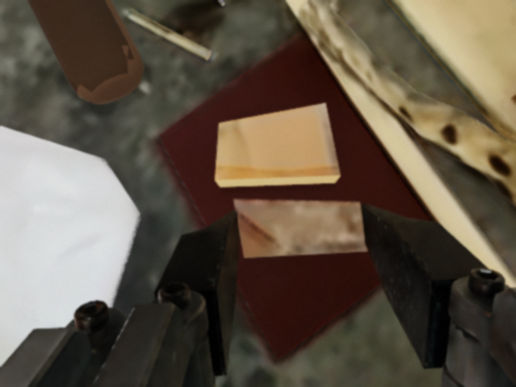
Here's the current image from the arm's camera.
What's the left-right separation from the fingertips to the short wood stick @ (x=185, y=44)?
Left by 50 mm.
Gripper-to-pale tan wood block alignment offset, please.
Right by 5 mm; up by 20 mm.
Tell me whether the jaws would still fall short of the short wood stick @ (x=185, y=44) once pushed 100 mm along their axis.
No.
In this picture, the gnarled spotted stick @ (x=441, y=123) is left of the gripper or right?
Right.
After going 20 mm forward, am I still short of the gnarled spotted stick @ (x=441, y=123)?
Yes.
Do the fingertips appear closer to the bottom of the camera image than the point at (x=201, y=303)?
No.
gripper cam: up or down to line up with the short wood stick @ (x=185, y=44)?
Up.
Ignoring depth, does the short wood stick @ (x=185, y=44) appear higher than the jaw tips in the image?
Yes.
